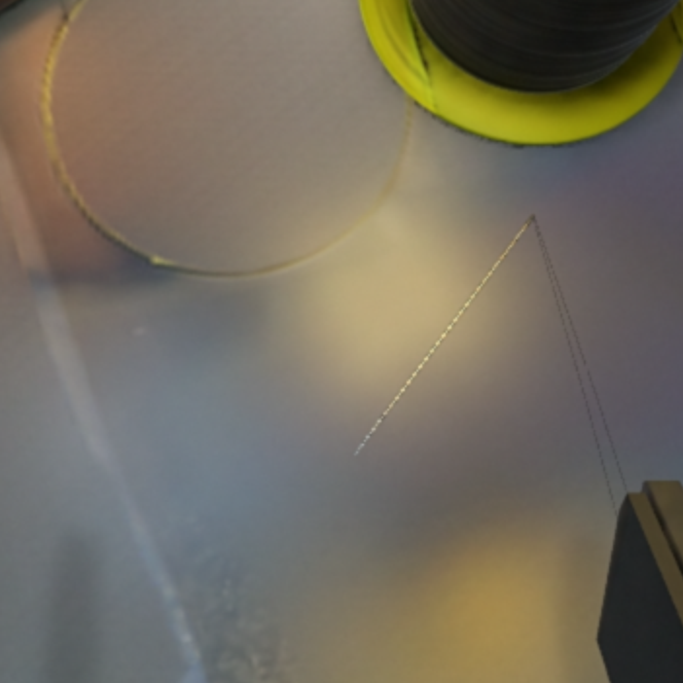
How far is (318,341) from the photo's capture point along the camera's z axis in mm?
180

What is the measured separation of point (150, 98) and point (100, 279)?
4.0 cm

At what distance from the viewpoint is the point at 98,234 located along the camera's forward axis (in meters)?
0.181

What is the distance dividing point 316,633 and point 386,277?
2.75 inches

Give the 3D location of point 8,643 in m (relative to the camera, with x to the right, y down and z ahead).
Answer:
(-0.060, 0.055, 0.165)

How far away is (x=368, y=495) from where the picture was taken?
17.5cm

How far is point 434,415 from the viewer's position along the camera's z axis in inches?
7.02

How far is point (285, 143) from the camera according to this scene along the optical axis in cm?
18.7

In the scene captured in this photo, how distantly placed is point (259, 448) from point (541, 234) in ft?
0.238

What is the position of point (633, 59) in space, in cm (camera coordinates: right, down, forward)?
(6.2, -6.0, 19.2)

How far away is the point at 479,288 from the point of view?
182mm

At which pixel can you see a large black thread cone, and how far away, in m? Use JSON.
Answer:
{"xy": [545, 43], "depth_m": 0.167}

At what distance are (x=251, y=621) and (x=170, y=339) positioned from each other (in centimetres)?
5.6

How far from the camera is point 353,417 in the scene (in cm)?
17.7

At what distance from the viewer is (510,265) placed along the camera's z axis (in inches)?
7.30
